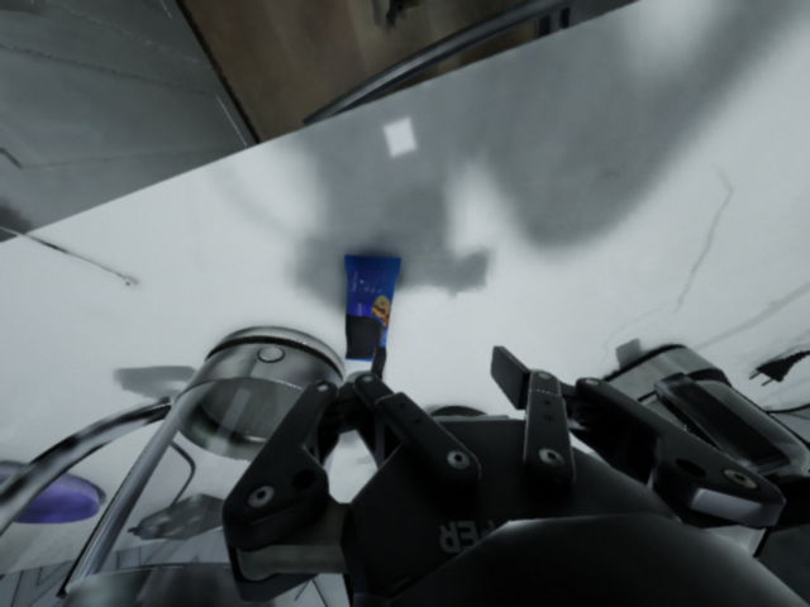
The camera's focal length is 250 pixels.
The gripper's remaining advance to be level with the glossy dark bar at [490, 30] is 11.0 cm.
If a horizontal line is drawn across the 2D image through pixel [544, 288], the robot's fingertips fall below it.
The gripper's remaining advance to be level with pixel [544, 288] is 9.5 cm.
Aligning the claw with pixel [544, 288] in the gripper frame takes 13.0 cm to the right and 2.7 cm up.
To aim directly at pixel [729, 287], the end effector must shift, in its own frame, up.
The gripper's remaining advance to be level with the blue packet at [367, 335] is 9.3 cm.
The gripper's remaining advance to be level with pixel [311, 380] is 6.1 cm.
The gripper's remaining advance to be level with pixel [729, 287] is 10.4 cm.
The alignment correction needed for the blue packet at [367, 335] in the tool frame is 5.7 cm to the left and 2.1 cm down.
